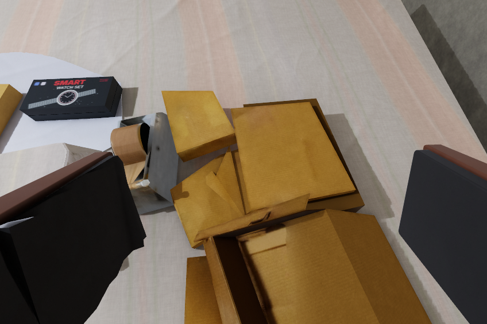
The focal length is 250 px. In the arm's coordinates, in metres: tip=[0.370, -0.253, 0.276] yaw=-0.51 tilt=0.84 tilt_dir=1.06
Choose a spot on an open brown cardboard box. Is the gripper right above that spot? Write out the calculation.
Open brown cardboard box: pixel (282, 303)
Spot straight below the gripper: (269, 268)
Gap right in the picture ≈ 0.018 m
Gap up in the picture ≈ -0.043 m
Picture right, in the arm's axes = (cos(yaw), sin(yaw)) = (cos(-0.51), sin(-0.51)) = (0.873, -0.488)
Picture up, in the arm's axes = (-sin(yaw), cos(yaw)) = (0.488, 0.873)
Move = gap right · picture right + gap up · picture up = 0.018 · (0.873, -0.488) + (-0.043) · (0.488, 0.873) = (-0.005, -0.046) m
Goal = tip + move = (0.370, -0.253) + (-0.005, -0.046) = (0.365, -0.299) m
Length of the move = √((-0.005)² + (-0.046)²) = 0.046 m
Lined up (within 0.02 m)? 0.046 ≥ 0.02, so no
